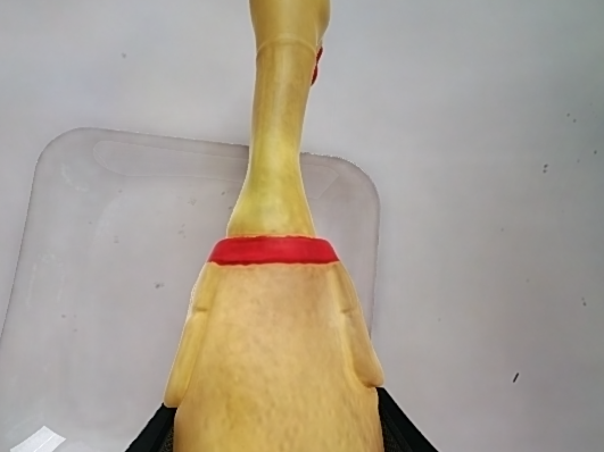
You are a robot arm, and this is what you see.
the yellow rubber chicken seen at 303,430 camera distance - 3.4 inches
farther object (point 93,329 | point 456,242) - point 456,242
3D distance between the yellow rubber chicken seen at 303,430 and point 355,108 - 8.8 inches
spatial distance point 456,242 to point 93,116 - 11.3 inches
sensor-to-point 93,116 distance - 9.0 inches
nearer item, point 366,258 vs point 355,108 - point 366,258
Distance (point 565,66, point 366,258) - 9.0 inches
